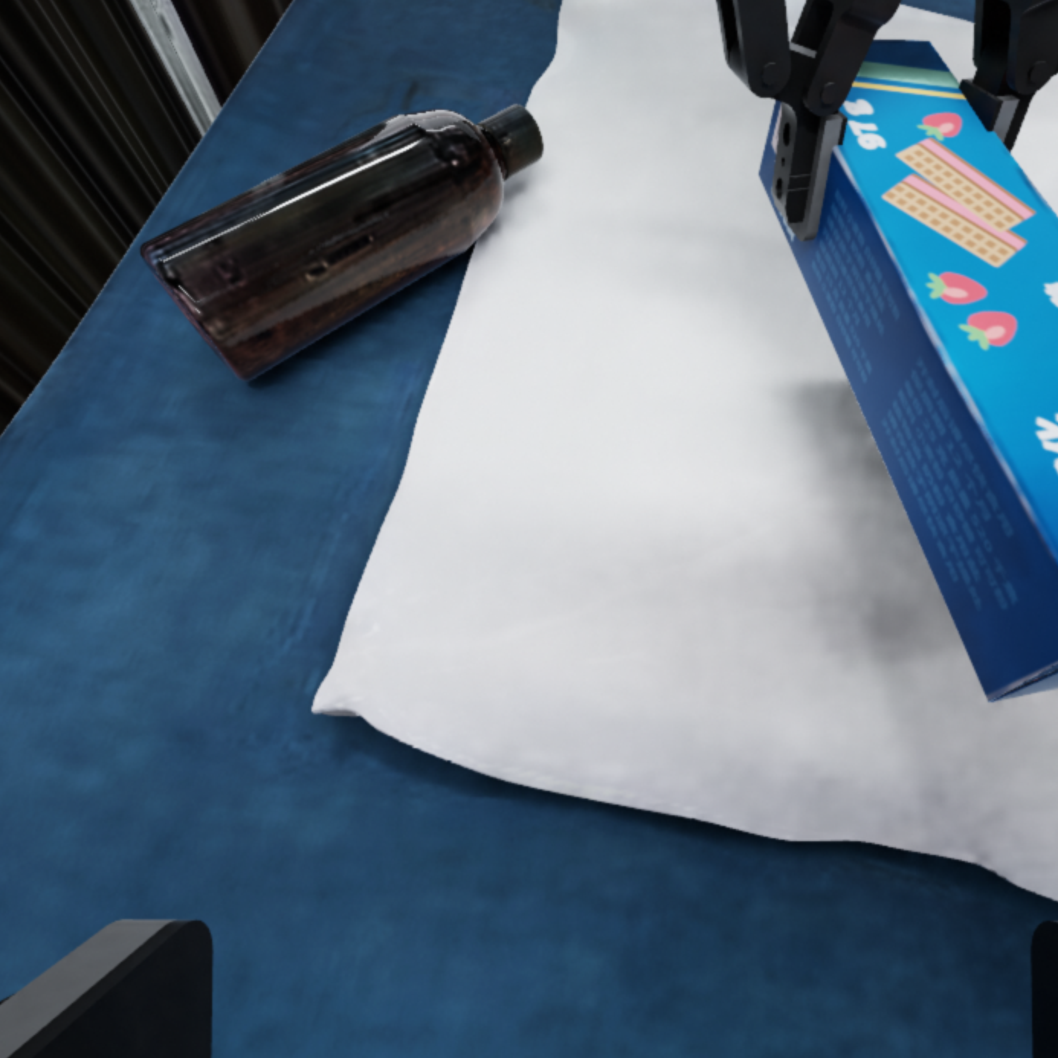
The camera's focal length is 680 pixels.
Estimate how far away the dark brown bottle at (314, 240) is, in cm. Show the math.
Real span ≈ 16.1 cm
Edges: (186, 318), (491, 135)
Span in pixels = sqrt((491 - 186)^2 + (318 - 135)^2) = 356 px
Depth = focal length * real span / span in pixels = 680 * 16.1 / 356 = 30.8 cm
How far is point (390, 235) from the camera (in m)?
0.306
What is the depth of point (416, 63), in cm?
43.8
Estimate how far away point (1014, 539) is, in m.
0.154
